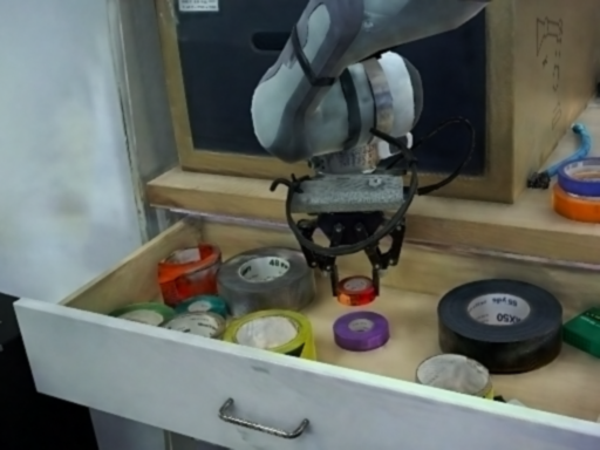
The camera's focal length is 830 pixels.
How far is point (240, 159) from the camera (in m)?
1.257
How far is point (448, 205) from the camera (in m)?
1.096
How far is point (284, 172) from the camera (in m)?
1.229
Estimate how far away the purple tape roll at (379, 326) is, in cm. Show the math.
True size ~ 7.2 cm
Opposite edges: (334, 334), (388, 328)
Apparent size = sqrt((388 - 334)**2 + (334 - 328)**2) = 54 px
Depth = focal length * true size / apparent size = 830 * 7.2 / 54 = 110.7 cm
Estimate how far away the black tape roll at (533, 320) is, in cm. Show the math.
True size ~ 14.8 cm
Opposite edges: (438, 326), (562, 326)
Apparent size = 562 - 438 = 124 px
Depth = focal length * true size / apparent size = 830 * 14.8 / 124 = 99.1 cm
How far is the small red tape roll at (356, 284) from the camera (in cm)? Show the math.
True size ~ 4.6 cm
Opposite edges: (337, 292), (373, 288)
Apparent size = sqrt((373 - 337)**2 + (292 - 288)**2) = 36 px
Depth = focal length * true size / apparent size = 830 * 4.6 / 36 = 106.1 cm
